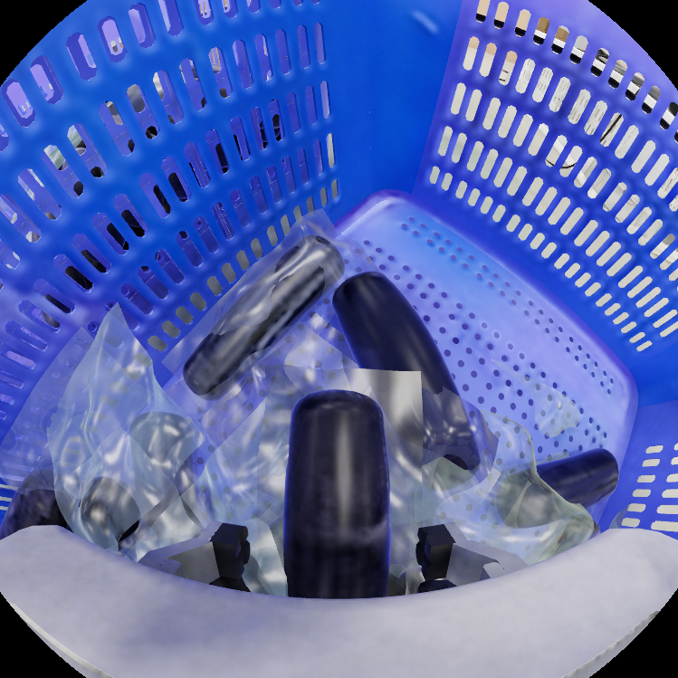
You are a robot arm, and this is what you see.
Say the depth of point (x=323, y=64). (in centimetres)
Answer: approximately 11.9cm
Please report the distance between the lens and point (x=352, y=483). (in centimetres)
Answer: approximately 10.0cm
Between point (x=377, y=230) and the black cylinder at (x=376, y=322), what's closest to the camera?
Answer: the black cylinder at (x=376, y=322)
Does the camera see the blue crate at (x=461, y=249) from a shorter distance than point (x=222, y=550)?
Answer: no
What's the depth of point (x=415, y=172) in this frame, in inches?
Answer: approximately 9.2in
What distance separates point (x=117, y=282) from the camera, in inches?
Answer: approximately 4.6in
